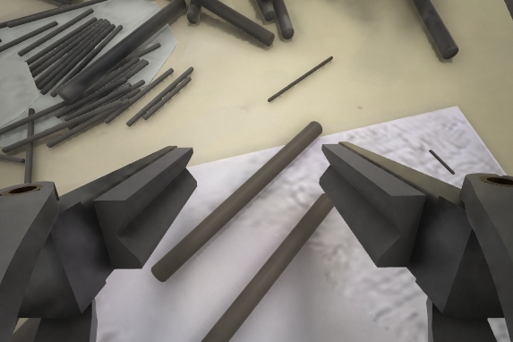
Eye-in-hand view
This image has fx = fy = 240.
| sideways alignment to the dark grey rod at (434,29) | Right: 150 millimetres. |
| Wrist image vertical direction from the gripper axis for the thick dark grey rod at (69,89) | Up. |
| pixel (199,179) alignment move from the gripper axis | Left: 38 millimetres, then down: 21 millimetres. |
